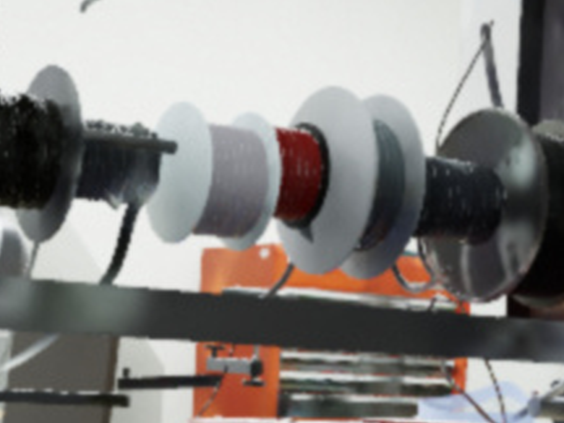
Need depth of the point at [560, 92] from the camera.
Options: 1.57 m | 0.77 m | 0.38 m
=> 1.57 m
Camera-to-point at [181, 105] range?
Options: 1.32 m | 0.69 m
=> 1.32 m
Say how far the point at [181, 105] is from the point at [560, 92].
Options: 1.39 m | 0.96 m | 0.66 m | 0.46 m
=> 0.46 m
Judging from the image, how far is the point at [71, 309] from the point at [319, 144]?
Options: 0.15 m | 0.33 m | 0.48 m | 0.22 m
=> 0.33 m
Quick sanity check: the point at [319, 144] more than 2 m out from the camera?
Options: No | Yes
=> No
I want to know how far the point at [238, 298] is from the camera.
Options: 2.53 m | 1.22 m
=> 1.22 m
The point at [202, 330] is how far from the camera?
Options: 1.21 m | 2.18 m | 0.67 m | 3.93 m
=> 1.21 m
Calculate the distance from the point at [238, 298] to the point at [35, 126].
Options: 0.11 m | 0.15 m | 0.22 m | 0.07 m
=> 0.22 m
